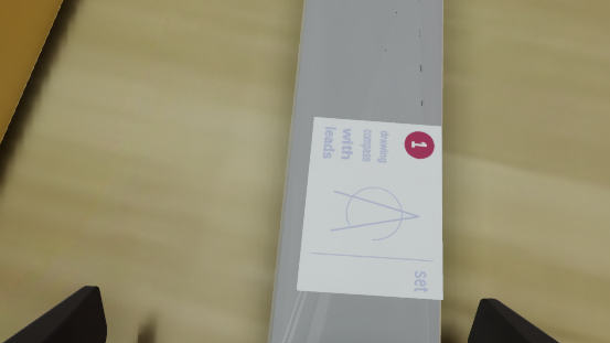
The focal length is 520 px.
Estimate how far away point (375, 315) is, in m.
0.131
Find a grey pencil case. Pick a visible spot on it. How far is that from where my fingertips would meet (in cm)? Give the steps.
Where the fingertips would meet: pixel (288, 313), depth ≈ 11.1 cm
Grey pencil case: pixel (350, 97), depth ≈ 15.0 cm
Ahead = object depth - fingertip depth = 15.0 - 11.1 = 3.9 cm
Right of the fingertips ≈ 1.9 cm
Down from the fingertips ≈ -5.3 cm
Straight-line distance = sqrt(ahead^2 + right^2 + down^2) = sqrt(3.9^2 + 1.9^2 + (-5.3)^2) = 6.8 cm
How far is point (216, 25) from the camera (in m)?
0.179
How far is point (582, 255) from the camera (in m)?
0.152
